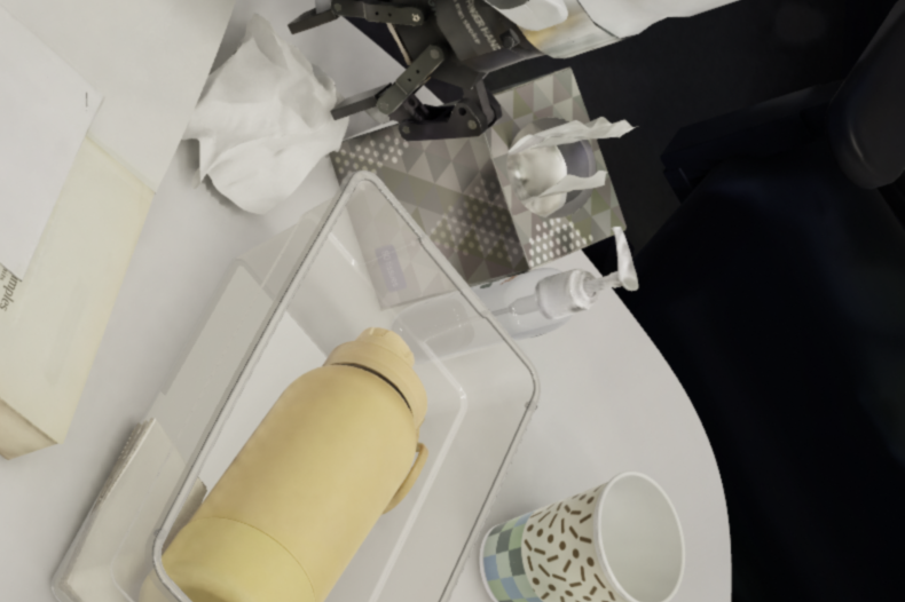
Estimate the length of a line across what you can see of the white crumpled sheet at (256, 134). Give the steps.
Real span ≈ 9.9 cm
Edges: (217, 189), (310, 62)
Span in pixels = √((310 - 217)² + (189 - 62)²) = 157 px
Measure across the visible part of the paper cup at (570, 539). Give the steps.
Real span ≈ 13.1 cm
Edges: (483, 539), (683, 539)
Span in pixels = 683 - 483 = 200 px
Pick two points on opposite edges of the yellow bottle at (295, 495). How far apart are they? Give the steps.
Real span ≈ 9.1 cm
Edges: (238, 452), (361, 544)
Span in pixels = √((361 - 238)² + (544 - 452)²) = 154 px
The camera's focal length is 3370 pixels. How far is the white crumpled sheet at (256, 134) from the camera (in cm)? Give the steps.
Distance = focal length × real span / span in pixels = 3370 × 9.9 / 157 = 212.5 cm
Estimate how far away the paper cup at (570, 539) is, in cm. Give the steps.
Distance = focal length × real span / span in pixels = 3370 × 13.1 / 200 = 220.7 cm
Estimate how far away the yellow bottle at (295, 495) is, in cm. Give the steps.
Distance = focal length × real span / span in pixels = 3370 × 9.1 / 154 = 199.1 cm
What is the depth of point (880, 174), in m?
2.76
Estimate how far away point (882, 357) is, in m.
2.94
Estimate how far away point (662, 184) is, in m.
3.70
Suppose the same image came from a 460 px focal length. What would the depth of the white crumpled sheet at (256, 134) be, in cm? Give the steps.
Distance = focal length × real span / span in pixels = 460 × 9.9 / 157 = 29.0 cm
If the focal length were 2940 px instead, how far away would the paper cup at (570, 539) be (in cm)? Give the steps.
Distance = focal length × real span / span in pixels = 2940 × 13.1 / 200 = 192.6 cm
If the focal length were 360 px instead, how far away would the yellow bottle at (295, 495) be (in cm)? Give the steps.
Distance = focal length × real span / span in pixels = 360 × 9.1 / 154 = 21.3 cm
